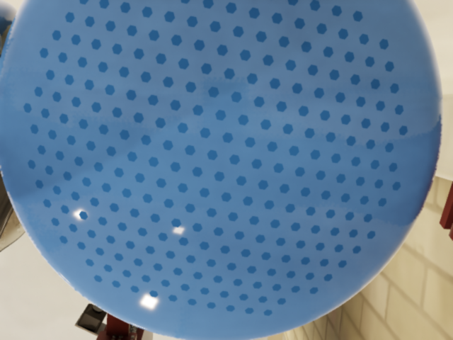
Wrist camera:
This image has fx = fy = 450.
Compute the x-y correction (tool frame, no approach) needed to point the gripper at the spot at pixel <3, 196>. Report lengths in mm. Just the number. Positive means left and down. (+124, +93)
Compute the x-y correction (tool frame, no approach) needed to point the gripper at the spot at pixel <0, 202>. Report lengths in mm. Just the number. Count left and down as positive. (+127, +97)
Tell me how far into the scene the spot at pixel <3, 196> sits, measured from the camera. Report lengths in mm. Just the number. 252
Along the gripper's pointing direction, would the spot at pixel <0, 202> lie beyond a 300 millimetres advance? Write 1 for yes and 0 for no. 0
